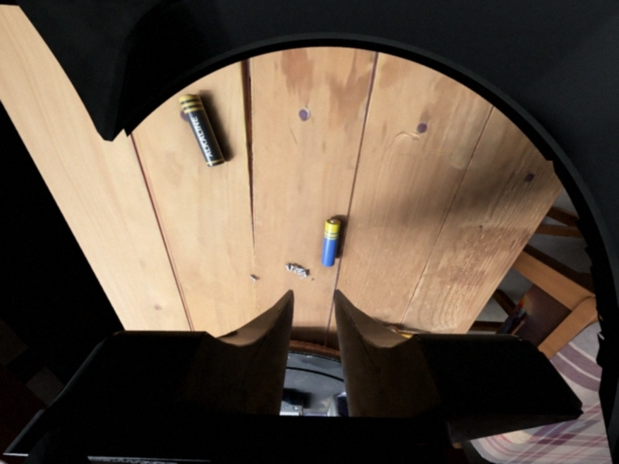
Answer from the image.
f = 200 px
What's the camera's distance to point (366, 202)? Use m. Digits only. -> 0.193
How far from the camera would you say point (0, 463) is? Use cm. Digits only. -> 30.6
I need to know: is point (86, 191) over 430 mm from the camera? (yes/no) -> no
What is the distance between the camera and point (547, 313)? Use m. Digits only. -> 0.314
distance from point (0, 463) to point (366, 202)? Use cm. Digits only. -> 64.7
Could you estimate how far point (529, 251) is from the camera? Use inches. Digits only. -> 13.8
